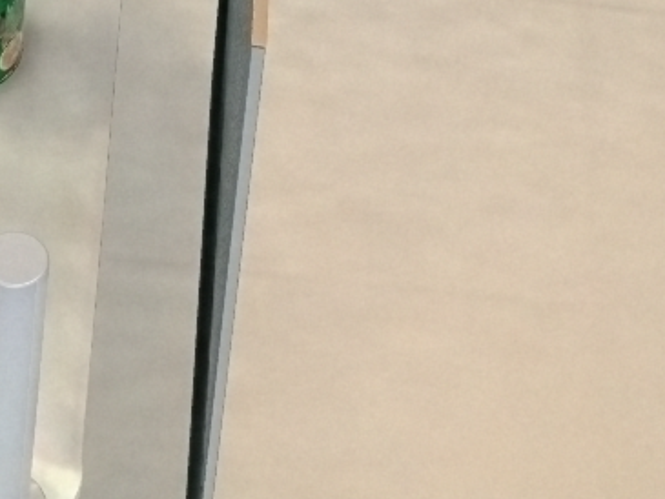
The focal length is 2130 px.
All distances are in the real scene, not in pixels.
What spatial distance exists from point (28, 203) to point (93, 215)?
0.105 feet

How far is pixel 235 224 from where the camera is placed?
788 mm

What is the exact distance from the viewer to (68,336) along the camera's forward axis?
990 millimetres

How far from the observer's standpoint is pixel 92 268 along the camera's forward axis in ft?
3.321

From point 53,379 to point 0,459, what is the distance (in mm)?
112

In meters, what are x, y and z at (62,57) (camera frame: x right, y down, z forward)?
(-0.137, -0.097, 1.078)

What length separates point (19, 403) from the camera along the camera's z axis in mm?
832

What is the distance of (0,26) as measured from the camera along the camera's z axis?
1.023m

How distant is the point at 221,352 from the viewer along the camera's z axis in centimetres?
86.1

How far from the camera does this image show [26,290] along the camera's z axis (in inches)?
30.09

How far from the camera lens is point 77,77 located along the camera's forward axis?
107.3 cm

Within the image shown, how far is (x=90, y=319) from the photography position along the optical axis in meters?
0.997

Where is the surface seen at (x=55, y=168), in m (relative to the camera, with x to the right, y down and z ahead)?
(-0.135, -0.040, 1.040)

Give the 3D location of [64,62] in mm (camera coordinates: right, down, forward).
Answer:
(-135, -94, 1077)
